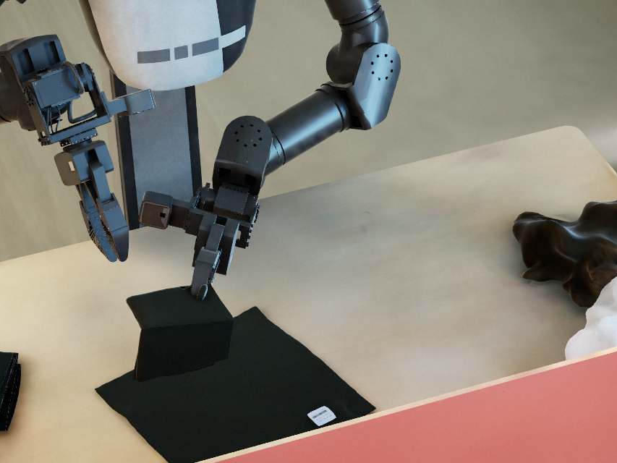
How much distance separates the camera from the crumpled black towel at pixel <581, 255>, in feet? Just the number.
10.3
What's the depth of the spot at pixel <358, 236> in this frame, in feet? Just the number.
10.9
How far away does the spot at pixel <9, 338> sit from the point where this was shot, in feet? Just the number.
10.3
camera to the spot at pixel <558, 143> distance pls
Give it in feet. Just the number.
11.5
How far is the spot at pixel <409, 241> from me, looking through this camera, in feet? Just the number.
10.8
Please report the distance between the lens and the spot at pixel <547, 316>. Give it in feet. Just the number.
10.3
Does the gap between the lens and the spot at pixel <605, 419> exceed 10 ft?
no
